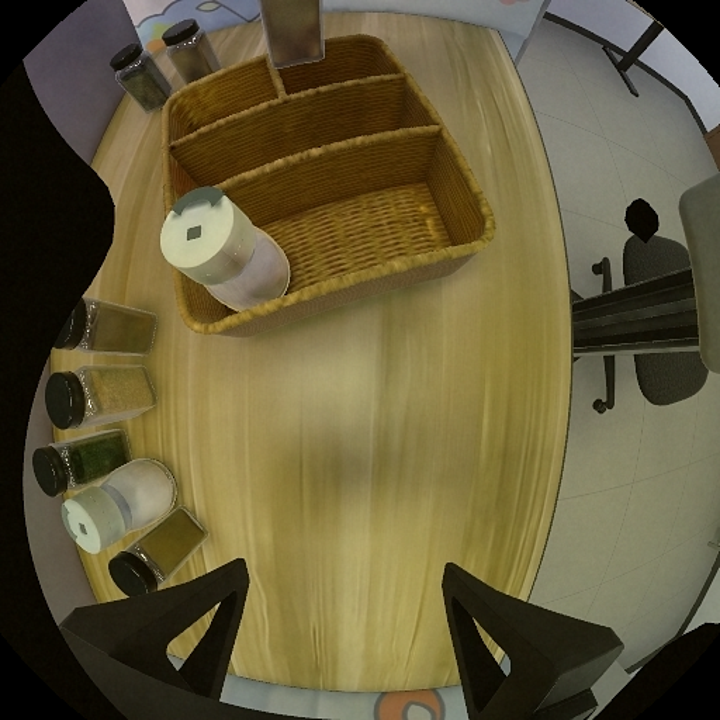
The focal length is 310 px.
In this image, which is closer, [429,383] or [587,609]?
[429,383]

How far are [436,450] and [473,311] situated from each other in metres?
0.12

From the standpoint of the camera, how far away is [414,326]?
253 millimetres

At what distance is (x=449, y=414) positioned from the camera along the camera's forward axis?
25.2 centimetres

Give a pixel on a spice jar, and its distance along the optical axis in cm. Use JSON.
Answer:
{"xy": [104, 393], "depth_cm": 18.3}

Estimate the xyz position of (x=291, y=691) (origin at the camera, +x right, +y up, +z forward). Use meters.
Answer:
(-0.092, -0.446, 0.240)

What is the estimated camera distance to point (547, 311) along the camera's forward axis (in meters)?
0.25

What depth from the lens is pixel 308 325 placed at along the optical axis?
253 millimetres

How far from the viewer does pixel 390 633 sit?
248 mm

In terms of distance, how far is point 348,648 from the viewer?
0.814 ft

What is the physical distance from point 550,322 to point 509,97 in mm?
290

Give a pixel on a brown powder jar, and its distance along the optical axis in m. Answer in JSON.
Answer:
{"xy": [123, 331], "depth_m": 0.206}

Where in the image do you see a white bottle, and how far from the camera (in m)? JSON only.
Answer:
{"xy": [141, 485], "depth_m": 0.200}

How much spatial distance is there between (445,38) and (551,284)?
387 millimetres

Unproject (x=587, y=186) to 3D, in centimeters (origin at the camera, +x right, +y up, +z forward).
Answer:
(104.9, 80.2, 100.9)

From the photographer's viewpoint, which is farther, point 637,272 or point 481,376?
point 637,272

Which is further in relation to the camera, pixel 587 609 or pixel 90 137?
pixel 587 609

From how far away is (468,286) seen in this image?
0.25 meters

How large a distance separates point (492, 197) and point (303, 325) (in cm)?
21.8

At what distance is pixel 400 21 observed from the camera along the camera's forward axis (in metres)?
0.26
